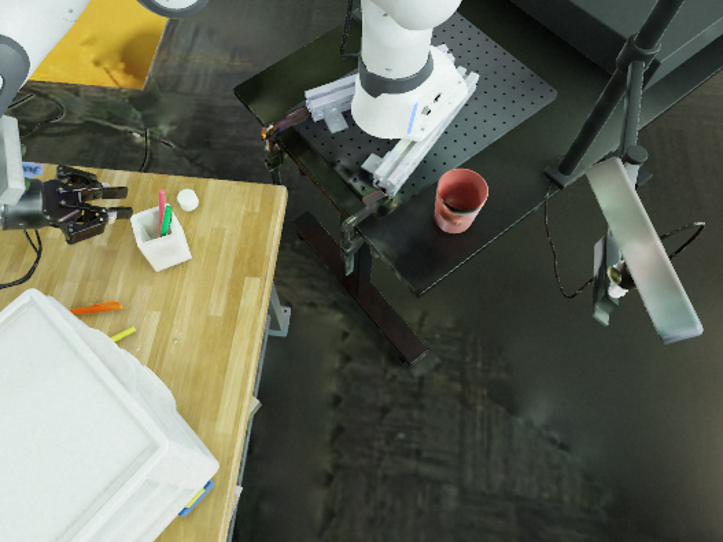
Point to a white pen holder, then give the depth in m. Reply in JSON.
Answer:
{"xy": [162, 253], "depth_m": 0.937}

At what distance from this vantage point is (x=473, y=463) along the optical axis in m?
1.615

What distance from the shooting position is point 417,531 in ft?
5.064

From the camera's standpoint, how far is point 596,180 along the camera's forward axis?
0.561m

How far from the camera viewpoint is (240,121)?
6.689ft

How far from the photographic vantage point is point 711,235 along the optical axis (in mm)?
1914

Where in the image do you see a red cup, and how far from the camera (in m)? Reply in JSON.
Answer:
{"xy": [461, 202], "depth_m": 1.041}

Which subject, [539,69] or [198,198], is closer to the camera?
[198,198]

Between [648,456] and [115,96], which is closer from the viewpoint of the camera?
[648,456]

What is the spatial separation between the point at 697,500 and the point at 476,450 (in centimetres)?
56.2

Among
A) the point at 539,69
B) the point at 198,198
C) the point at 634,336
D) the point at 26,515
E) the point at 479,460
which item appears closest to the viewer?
the point at 26,515

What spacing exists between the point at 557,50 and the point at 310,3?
1410 mm

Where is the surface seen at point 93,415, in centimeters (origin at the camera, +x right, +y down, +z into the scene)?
(-29.0, 15.4, 59.4)

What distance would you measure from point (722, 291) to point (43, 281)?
1.868m

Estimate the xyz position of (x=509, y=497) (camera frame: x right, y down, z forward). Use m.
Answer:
(0.380, 0.591, 1.587)

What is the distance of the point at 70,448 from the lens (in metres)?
0.580

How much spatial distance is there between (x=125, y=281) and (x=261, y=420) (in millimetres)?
782

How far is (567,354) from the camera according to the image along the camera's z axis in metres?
1.744

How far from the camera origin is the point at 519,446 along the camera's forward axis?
64.47 inches
